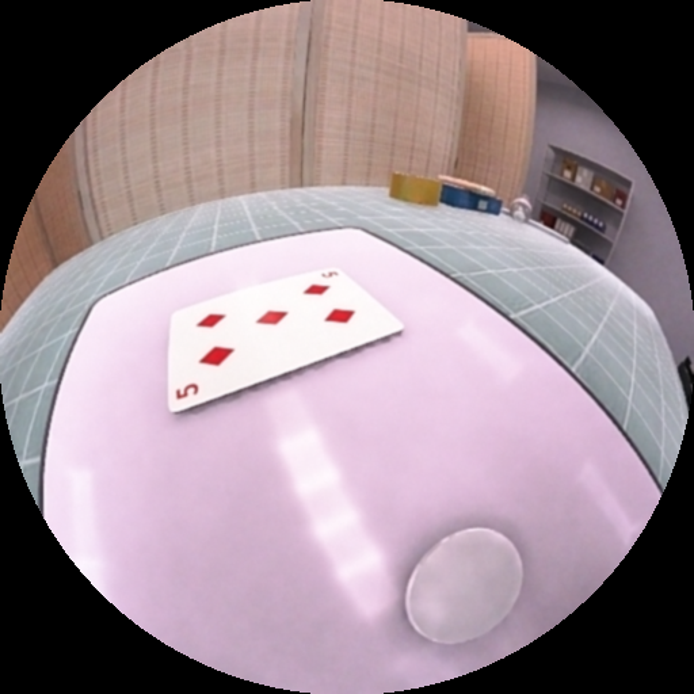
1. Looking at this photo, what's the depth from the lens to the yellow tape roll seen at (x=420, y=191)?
It's about 33.0 cm away.
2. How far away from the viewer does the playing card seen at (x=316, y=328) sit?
Close to 8.6 cm.
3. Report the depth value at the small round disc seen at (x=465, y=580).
Maybe 2.7 cm.
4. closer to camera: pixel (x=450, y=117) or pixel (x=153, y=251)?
Pixel (x=153, y=251) is nearer the lens.
